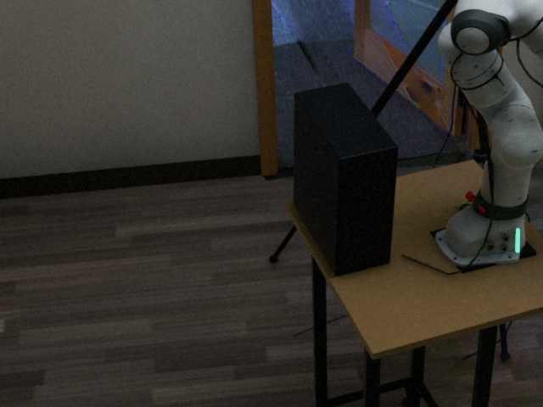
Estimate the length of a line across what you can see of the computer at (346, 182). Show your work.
Real size ≈ 46.7 cm
Edges: (346, 82), (346, 274)
Apparent size = 274 − 82 = 192 px
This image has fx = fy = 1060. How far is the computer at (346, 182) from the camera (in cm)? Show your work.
Distance = focal length × real size ÷ apparent size = 1060 × 46.7 ÷ 192 = 257.8 cm
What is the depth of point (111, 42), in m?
3.876
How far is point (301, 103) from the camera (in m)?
2.521
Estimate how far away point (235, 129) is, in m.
4.153
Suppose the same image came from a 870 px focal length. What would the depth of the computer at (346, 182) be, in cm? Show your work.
Distance = focal length × real size ÷ apparent size = 870 × 46.7 ÷ 192 = 211.6 cm
